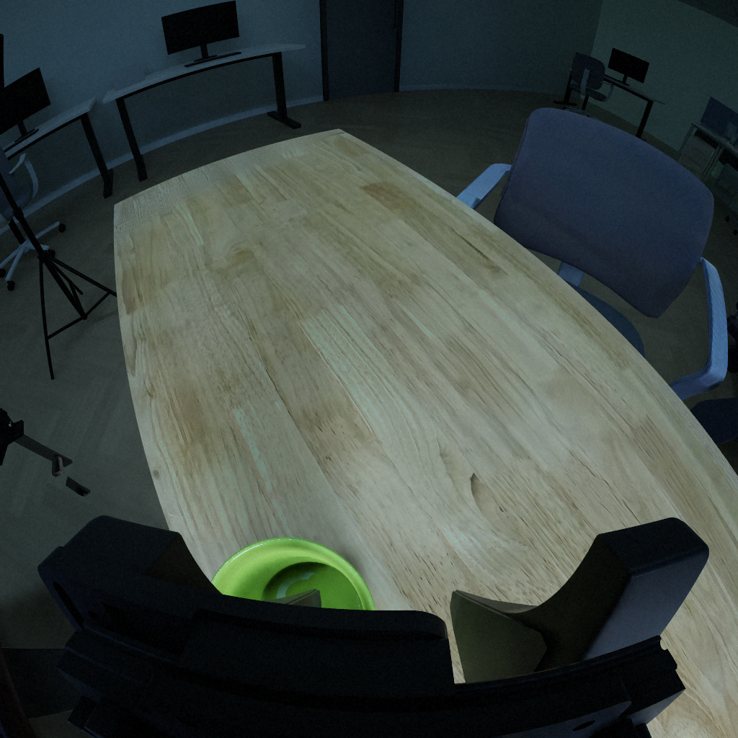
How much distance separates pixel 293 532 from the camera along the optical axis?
0.822ft

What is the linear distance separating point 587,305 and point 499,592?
1.136ft

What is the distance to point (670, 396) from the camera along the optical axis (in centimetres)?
32.1

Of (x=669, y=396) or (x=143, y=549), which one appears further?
(x=669, y=396)

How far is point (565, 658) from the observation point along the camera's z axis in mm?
45

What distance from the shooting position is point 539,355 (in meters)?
0.347

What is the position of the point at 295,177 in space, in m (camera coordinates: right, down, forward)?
(-0.124, -0.324, 0.551)

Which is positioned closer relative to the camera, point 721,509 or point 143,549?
point 143,549

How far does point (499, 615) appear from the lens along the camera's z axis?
0.253ft

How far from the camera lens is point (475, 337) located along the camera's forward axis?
0.358 meters

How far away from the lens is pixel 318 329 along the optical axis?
0.360 metres

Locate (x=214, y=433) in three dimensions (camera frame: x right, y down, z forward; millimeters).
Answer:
(-134, 56, 294)

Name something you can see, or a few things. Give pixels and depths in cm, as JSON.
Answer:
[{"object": "office chair", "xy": [623, 182], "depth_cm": 56.3}]

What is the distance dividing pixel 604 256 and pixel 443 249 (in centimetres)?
51.6

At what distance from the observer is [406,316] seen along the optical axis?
0.372 meters

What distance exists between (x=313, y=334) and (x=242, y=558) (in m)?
0.237

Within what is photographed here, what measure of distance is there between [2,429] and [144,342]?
230mm

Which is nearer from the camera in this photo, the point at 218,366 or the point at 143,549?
the point at 143,549
